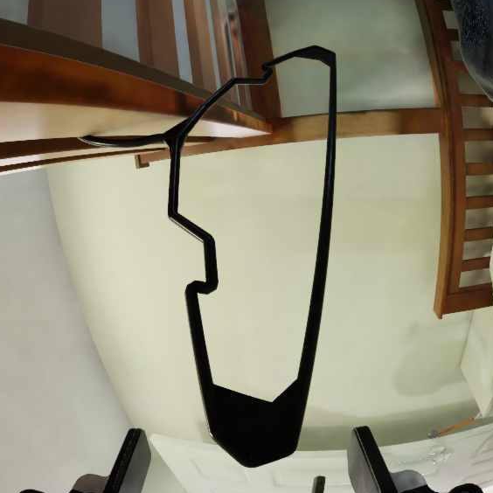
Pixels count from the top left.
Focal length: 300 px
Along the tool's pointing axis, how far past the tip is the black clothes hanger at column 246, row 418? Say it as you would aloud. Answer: Seven millimetres
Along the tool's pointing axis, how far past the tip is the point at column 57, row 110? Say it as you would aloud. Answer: Thirty-two millimetres
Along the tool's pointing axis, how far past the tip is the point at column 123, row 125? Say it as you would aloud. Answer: One hundred thirty-seven millimetres
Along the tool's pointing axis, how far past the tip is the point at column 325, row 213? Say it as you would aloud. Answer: Eighty-four millimetres
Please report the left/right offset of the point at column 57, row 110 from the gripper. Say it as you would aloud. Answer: Left: ninety-five millimetres
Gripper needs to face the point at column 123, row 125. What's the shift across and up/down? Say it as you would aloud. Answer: Left: one hundred one millimetres / up: one hundred fifty-two millimetres
